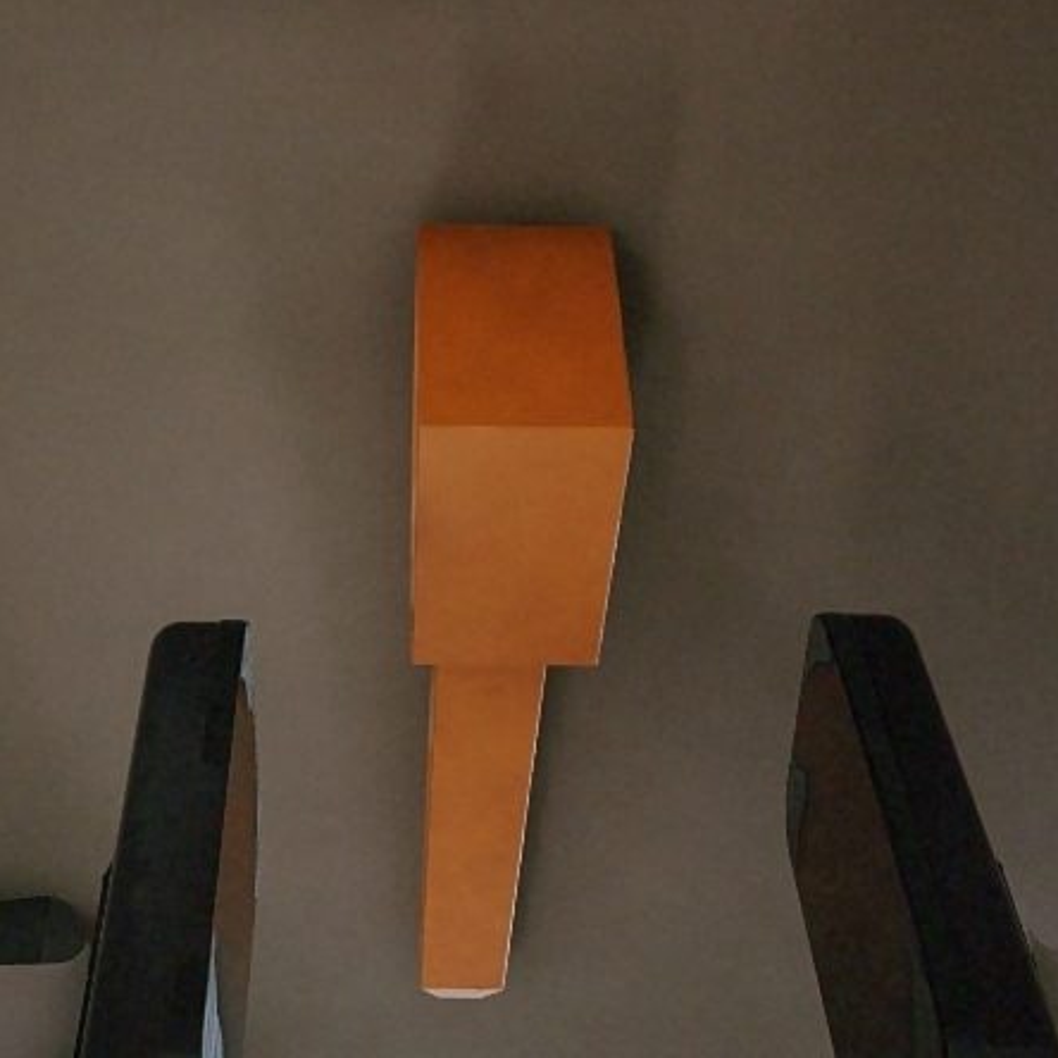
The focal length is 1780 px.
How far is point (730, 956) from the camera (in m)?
0.270
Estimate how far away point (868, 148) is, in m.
0.160
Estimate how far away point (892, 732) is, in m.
0.109
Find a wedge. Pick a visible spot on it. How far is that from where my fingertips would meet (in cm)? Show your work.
Where the fingertips would meet: pixel (525, 706), depth ≈ 12.7 cm
Wedge: pixel (527, 501), depth ≈ 15.4 cm
Forward = object depth − fingertip depth = 15.4 − 12.7 = 2.7 cm
Right of the fingertips ≈ 0.2 cm
Down from the fingertips ≈ -1.3 cm
Distance = √(forward² + right² + down²) = √(2.7² + 0.2² + (-1.3)²) = 3.0 cm
